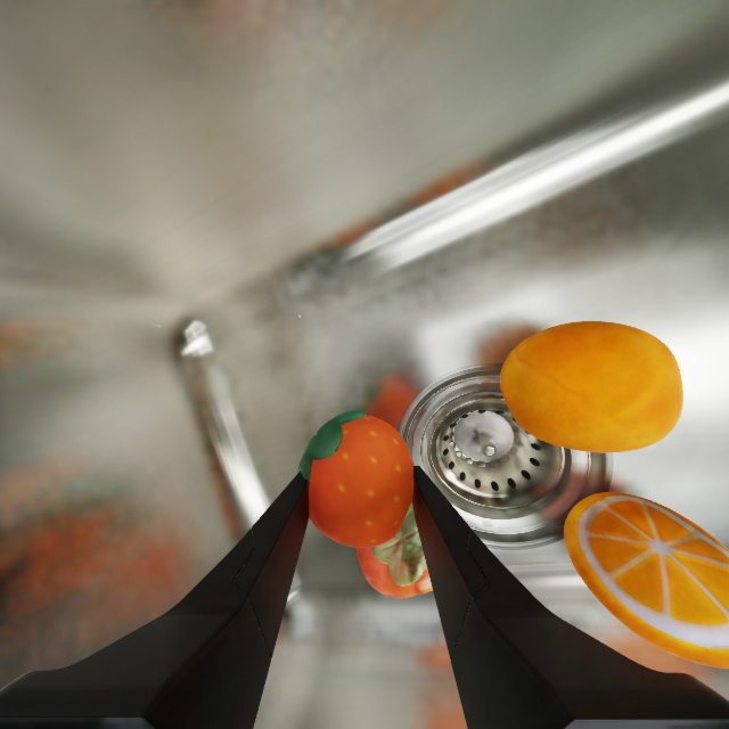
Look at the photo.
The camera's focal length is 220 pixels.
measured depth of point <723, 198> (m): 0.103
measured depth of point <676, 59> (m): 0.090
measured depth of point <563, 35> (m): 0.072
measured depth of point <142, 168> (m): 0.070
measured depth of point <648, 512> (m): 0.103
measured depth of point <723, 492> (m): 0.115
